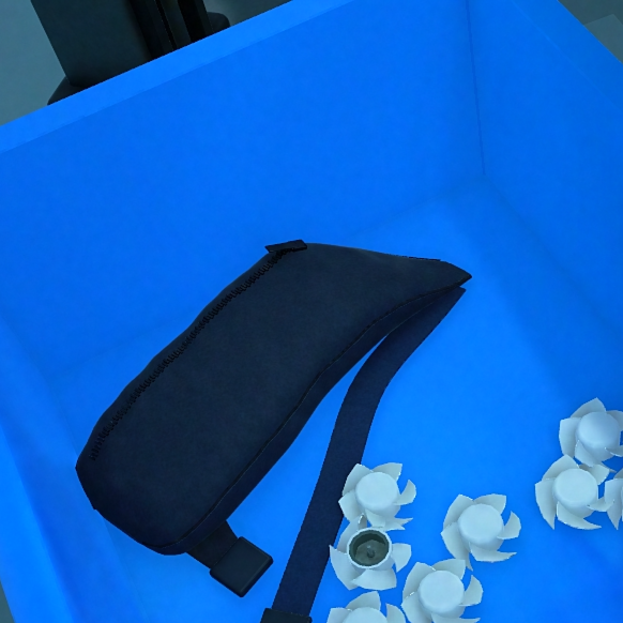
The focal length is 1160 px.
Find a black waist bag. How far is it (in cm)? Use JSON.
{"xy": [145, 443], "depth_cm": 64.3}
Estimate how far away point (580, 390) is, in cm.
69.0
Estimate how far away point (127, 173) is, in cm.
66.0
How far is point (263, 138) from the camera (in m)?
0.69
